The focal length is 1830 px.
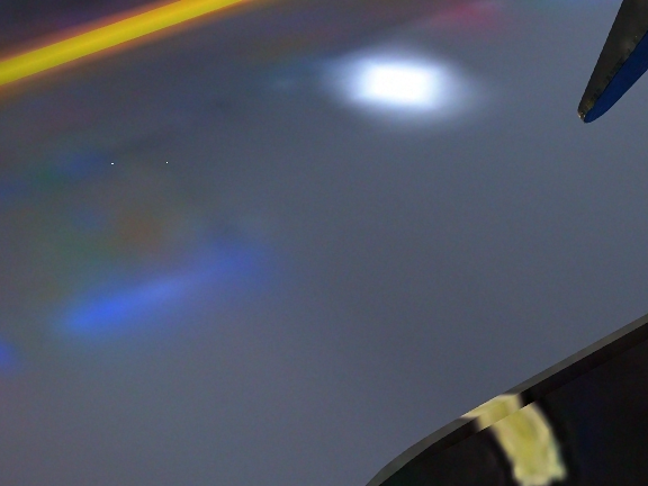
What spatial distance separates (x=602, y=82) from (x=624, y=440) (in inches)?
7.96

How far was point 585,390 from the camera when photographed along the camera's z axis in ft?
1.606

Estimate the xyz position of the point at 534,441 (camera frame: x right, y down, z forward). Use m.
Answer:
(0.055, 0.052, 0.477)

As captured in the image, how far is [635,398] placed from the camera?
0.495 meters

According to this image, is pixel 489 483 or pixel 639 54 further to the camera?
pixel 489 483

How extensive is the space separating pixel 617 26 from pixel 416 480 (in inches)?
7.38

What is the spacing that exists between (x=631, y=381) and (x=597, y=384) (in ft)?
0.033

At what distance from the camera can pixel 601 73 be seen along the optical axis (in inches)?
12.21

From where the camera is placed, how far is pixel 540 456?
47.8 cm

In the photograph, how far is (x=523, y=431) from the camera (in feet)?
1.567

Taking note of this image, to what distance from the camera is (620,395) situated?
19.39 inches

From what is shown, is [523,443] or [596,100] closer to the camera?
[596,100]

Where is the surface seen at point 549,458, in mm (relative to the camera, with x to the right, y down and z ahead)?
(59, 56, 480)

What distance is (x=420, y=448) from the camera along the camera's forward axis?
47.3 centimetres

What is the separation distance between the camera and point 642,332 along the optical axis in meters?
0.510

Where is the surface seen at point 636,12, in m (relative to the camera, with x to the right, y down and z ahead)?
(0.051, -0.038, 0.301)

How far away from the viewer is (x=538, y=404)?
483 millimetres

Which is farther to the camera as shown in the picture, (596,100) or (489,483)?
(489,483)

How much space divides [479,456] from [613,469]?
4.3 centimetres
